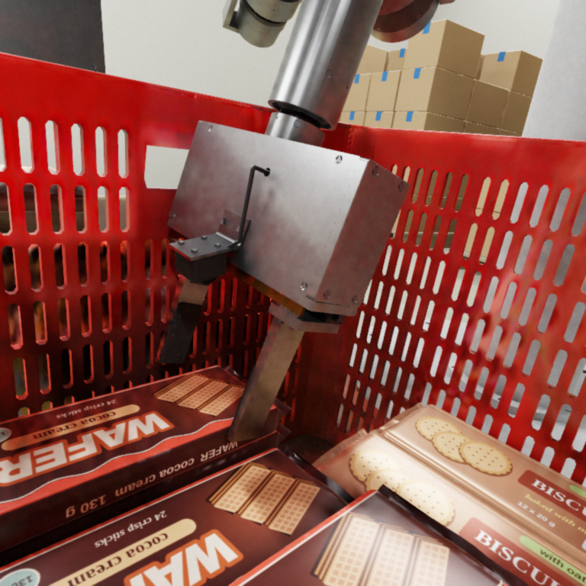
What's the z-distance of the biscuit pack near 536,500 from the camera? Measure in cm. Answer: 31.2
What's the z-distance of the red plastic crate near 320,371 from the camera? Measure in cm. Answer: 52.9
What's the z-distance of the spot at 152,199 from the camera? Measure in cm. Answer: 33.6
What's the z-distance of the spot at 536,300 from the camera? Measure in cm. Answer: 34.9
